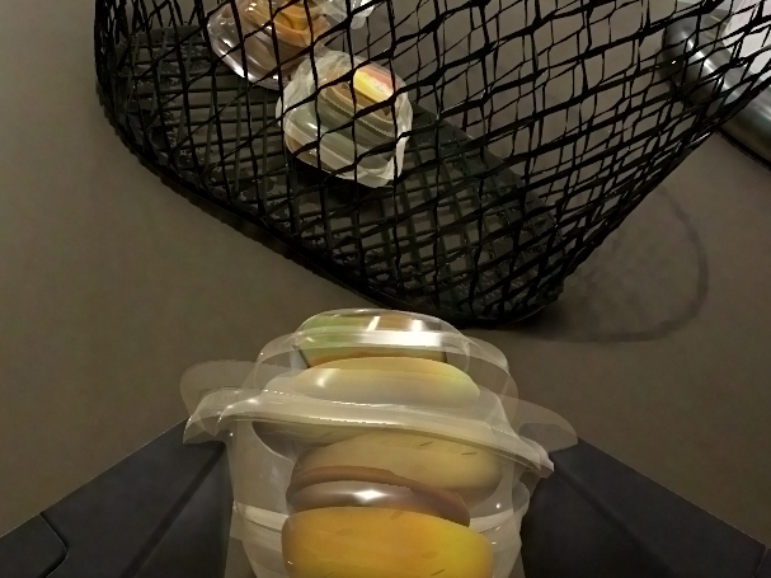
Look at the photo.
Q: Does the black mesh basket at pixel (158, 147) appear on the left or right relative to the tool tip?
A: Left
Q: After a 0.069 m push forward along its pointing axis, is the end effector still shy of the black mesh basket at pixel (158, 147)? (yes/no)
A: Yes
